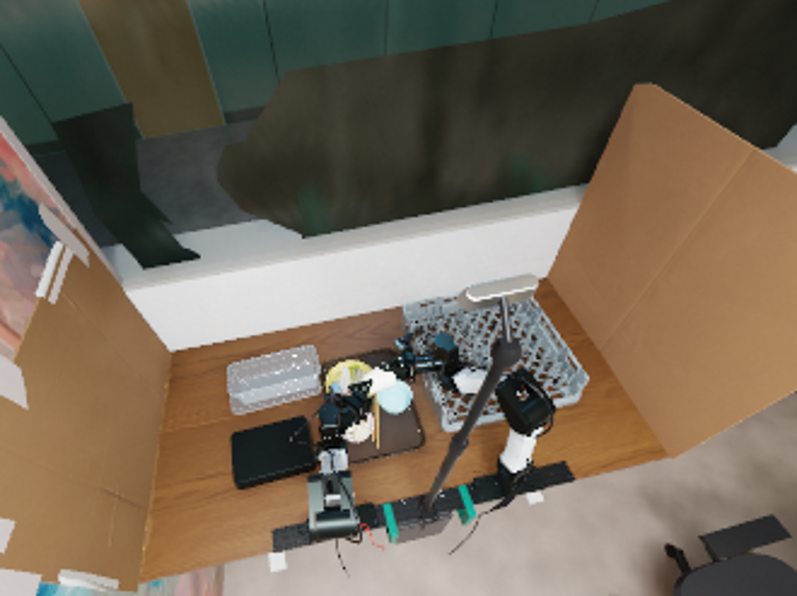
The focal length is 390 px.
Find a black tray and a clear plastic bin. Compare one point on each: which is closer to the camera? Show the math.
Black tray: at (262, 459), depth ≈ 121.2 cm
Clear plastic bin: at (305, 372), depth ≈ 143.8 cm
Depths: 121.2 < 143.8
Closer: black tray
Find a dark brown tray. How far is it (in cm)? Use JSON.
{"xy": [392, 433], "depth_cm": 128.0}
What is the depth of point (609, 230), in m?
1.250
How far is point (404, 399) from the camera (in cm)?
134.6
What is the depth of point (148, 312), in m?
1.357
